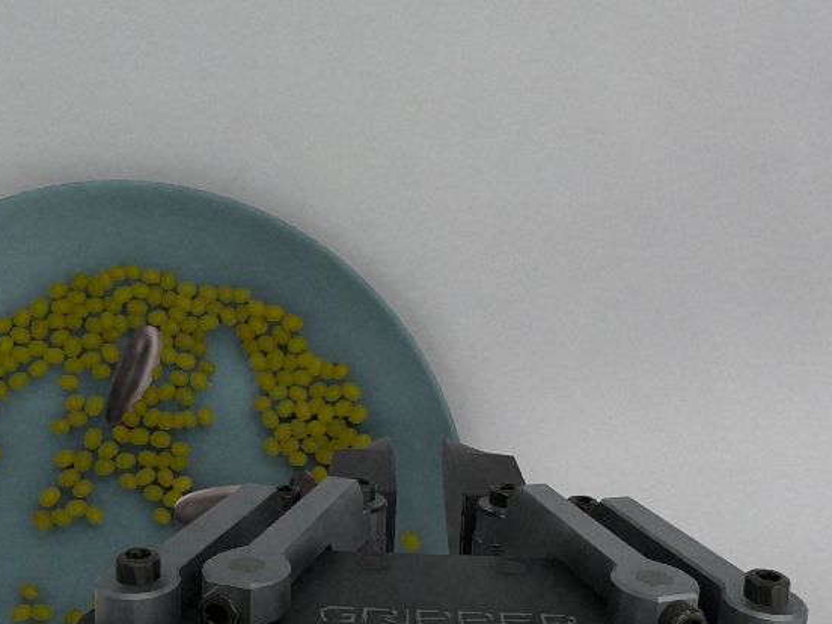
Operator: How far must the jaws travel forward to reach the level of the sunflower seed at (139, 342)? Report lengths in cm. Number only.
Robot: 3.2
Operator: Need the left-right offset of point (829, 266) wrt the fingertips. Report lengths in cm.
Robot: right by 11.9
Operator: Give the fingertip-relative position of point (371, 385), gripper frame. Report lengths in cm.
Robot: left by 1.1 / up by 0.8 / forward by 2.6
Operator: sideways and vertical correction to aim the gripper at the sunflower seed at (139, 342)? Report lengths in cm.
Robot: left by 7.4 / up by 1.9
